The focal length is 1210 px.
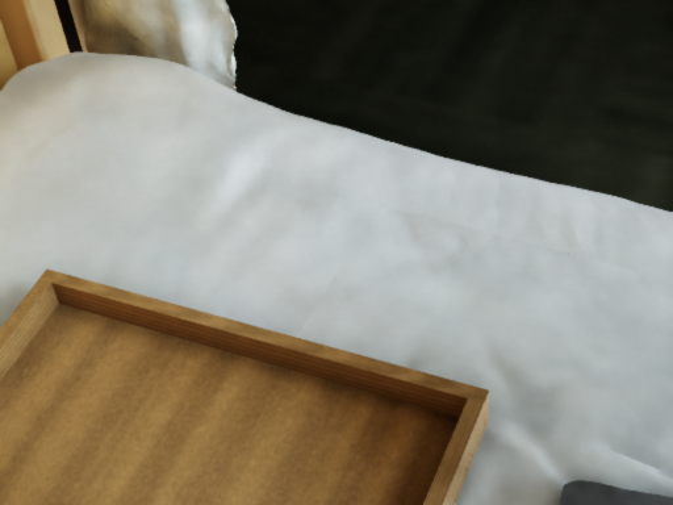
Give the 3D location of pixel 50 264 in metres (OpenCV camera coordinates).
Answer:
(-0.164, 0.007, 0.695)

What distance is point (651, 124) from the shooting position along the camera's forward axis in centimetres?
174.1

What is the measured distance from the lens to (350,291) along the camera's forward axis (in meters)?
0.666

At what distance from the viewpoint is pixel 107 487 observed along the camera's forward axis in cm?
57.7

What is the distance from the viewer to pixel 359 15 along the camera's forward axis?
1.986 m

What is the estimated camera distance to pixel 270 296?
0.666 m

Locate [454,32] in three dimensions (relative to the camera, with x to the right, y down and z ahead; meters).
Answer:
(0.187, -0.350, 1.933)

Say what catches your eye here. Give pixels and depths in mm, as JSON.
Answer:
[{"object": "wooden tray wall", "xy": [108, 297], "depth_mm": 640}]

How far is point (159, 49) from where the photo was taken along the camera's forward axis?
2.851ft

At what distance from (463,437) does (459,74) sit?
4.430ft

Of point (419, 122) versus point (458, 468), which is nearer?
point (458, 468)

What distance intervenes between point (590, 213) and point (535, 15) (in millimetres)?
1316

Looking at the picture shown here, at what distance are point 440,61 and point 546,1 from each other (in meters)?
0.227

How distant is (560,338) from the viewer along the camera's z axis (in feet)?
2.064

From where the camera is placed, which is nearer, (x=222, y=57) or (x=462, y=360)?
(x=462, y=360)

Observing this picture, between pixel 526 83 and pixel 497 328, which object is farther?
pixel 526 83

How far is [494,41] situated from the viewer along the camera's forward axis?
1.907 m

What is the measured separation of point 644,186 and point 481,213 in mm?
1008
